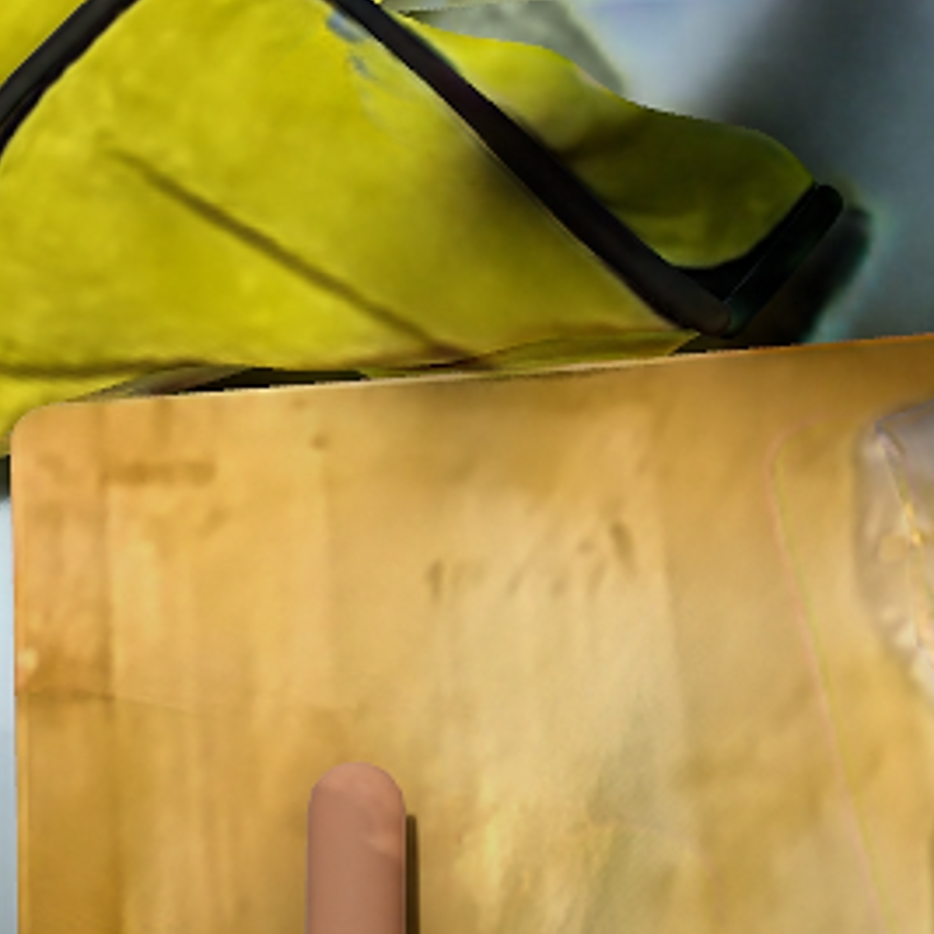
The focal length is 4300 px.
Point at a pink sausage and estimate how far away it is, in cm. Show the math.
Position in the image: (365, 816)
Endpoints: (307, 853), (404, 853)
Span in pixels = 404 - 307 = 97 px
True span ≈ 1.8 cm
Distance = focal length * true span / span in pixels = 4300 * 1.8 / 97 = 79.8 cm
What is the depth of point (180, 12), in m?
0.891
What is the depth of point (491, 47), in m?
0.900
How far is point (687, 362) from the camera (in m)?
0.887
